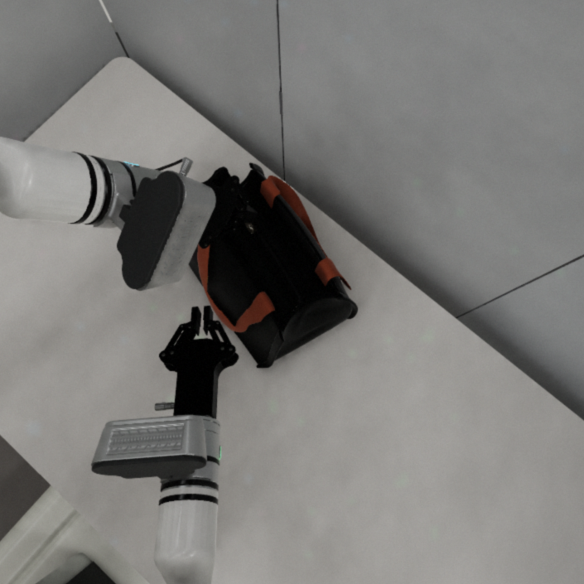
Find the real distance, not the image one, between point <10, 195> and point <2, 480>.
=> about 1408 mm
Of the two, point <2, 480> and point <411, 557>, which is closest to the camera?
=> point <411, 557>
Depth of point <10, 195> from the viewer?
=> about 341 mm
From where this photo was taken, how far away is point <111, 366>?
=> about 752 mm
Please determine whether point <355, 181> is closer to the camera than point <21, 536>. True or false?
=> true
